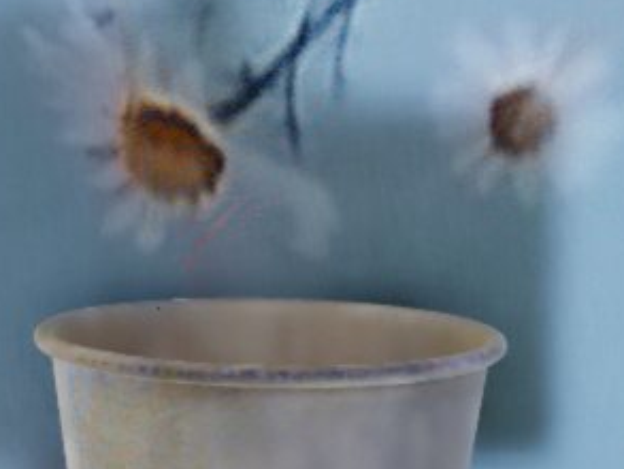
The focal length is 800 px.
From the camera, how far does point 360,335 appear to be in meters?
0.168

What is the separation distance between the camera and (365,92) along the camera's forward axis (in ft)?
0.596

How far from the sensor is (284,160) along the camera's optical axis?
179 millimetres

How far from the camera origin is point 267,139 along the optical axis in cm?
17.9

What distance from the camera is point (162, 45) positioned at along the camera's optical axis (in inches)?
7.01

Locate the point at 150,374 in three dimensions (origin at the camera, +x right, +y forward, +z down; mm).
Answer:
(-21, 100, 18)

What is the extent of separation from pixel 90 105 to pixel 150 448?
0.310 ft

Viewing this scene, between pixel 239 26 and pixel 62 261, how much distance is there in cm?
6.4

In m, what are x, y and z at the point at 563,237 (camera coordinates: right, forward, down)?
(0.055, 0.183, 0.001)

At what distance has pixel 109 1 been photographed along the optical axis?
17.8cm

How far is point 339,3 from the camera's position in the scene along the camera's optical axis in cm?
18.3

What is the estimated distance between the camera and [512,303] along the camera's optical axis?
0.593 feet

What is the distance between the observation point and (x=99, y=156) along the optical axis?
17.5cm

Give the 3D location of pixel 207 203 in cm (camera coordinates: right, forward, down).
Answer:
(-2.3, 17.6, -0.6)

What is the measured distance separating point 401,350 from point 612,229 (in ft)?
0.191
